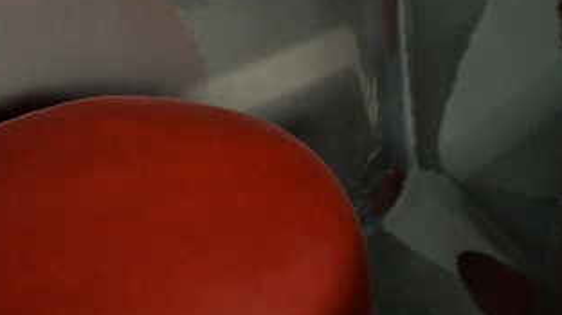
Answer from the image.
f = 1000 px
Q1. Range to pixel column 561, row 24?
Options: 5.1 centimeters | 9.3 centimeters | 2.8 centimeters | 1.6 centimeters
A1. 9.3 centimeters

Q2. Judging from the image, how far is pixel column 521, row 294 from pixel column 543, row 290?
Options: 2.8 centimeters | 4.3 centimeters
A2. 2.8 centimeters

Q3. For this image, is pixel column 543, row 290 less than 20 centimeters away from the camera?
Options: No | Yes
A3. Yes

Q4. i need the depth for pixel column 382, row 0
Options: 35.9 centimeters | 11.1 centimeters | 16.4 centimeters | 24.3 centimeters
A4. 11.1 centimeters

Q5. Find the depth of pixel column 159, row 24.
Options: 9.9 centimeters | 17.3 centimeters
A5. 9.9 centimeters

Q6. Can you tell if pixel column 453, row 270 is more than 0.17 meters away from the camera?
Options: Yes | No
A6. No

